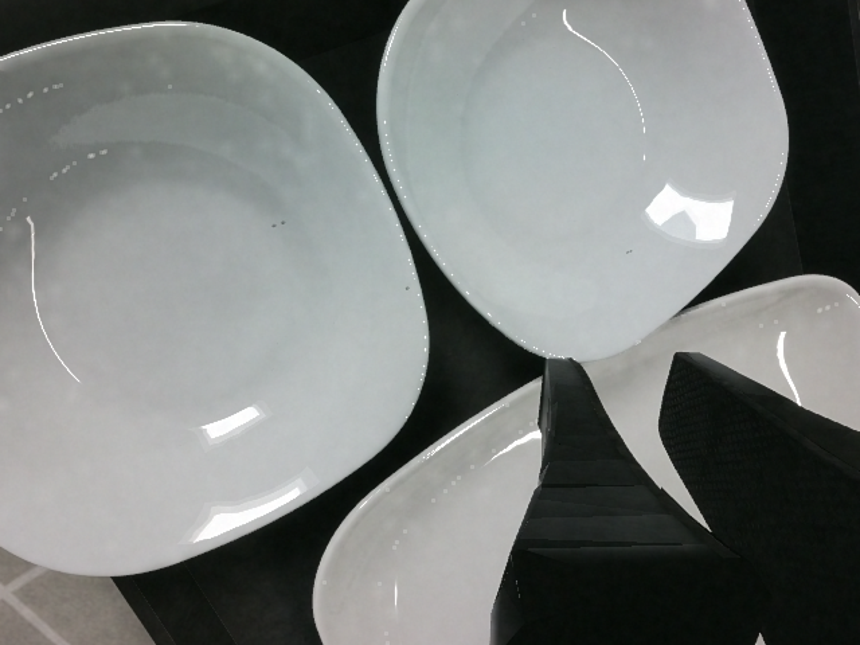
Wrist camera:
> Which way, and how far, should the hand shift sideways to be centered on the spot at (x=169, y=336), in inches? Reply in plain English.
The lateral move that lines the hand up with the spot at (x=169, y=336) is 4.6 in to the left.
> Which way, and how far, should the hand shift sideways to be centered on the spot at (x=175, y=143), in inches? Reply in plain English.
The lateral move that lines the hand up with the spot at (x=175, y=143) is 4.3 in to the left.
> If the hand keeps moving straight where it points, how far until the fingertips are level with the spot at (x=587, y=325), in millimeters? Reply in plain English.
The forward distance from the fingertips along the gripper's axis to the spot at (x=587, y=325) is 49 mm.
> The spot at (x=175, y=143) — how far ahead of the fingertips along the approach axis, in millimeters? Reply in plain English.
The axial distance from the jaws to the spot at (x=175, y=143) is 47 mm.
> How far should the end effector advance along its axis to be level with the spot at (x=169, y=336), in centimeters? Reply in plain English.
To be level with the spot at (x=169, y=336), the gripper must still advance 3.6 cm.
